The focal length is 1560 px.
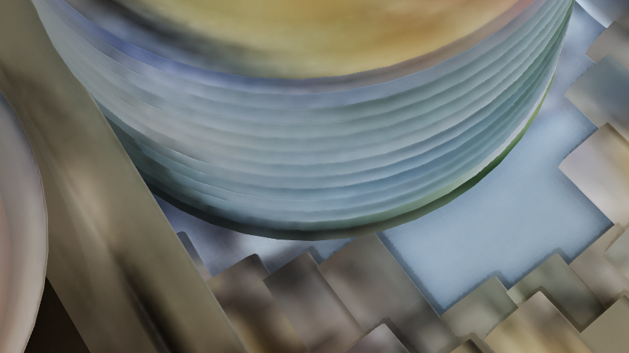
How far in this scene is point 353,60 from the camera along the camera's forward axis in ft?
0.913

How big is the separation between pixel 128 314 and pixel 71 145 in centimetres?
3.9

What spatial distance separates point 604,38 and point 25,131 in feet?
0.485

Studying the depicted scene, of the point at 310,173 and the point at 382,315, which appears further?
the point at 382,315

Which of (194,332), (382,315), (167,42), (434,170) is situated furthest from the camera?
(382,315)

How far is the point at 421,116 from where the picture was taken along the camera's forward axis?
0.312 meters

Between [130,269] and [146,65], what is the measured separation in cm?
5.2

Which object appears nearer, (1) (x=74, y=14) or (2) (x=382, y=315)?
(1) (x=74, y=14)

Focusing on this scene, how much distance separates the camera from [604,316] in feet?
1.196

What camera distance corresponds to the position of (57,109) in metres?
0.337

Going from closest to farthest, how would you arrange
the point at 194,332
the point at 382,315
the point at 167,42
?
the point at 167,42
the point at 194,332
the point at 382,315

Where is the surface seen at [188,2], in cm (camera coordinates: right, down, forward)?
(-2.4, -3.3, 29.3)

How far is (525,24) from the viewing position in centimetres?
30.3

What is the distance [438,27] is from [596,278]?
117 mm

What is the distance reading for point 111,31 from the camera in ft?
0.925

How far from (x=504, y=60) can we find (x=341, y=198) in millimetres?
55

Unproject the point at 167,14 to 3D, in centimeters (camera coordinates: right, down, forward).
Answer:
(-2.7, -3.0, 28.7)

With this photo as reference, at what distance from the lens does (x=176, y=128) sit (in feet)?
1.050

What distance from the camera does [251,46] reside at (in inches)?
11.10

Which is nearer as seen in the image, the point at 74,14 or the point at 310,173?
the point at 74,14

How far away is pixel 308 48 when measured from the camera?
0.282 metres

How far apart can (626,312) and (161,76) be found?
0.134 metres

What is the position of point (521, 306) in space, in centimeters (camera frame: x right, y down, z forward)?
(4.8, 3.1, 36.6)
